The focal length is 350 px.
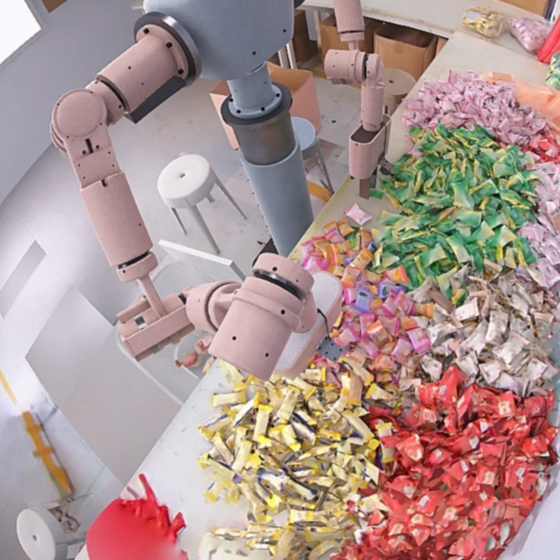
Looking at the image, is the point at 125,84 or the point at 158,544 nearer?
the point at 125,84

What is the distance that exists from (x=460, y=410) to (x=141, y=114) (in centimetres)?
77.8

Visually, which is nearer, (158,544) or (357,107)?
(158,544)

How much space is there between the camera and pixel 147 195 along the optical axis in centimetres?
206.9

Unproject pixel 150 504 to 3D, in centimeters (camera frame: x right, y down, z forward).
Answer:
(-30.6, 52.6, 65.4)

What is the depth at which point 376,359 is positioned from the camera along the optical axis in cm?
66.9

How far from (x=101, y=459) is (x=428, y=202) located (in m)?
1.812

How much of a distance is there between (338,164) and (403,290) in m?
1.308

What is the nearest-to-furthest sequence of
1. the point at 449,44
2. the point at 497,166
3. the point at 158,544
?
the point at 158,544
the point at 497,166
the point at 449,44

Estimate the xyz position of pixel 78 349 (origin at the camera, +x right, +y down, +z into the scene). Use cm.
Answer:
(-114.4, 40.7, 171.2)

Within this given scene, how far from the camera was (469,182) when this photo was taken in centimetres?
72.2

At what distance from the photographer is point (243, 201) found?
188.7cm

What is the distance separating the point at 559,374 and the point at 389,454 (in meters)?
0.399

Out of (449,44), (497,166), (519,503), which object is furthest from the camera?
(449,44)

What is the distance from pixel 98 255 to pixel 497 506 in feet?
7.267

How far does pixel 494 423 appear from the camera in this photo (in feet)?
1.657

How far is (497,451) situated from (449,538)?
188 millimetres

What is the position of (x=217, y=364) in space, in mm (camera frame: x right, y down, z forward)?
(-145, 196, 778)

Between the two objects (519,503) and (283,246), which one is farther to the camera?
(283,246)

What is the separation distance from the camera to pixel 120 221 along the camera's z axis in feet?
1.436

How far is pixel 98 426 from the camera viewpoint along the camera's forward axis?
1509mm

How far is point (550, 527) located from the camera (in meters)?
0.349

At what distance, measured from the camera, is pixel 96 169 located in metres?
0.426
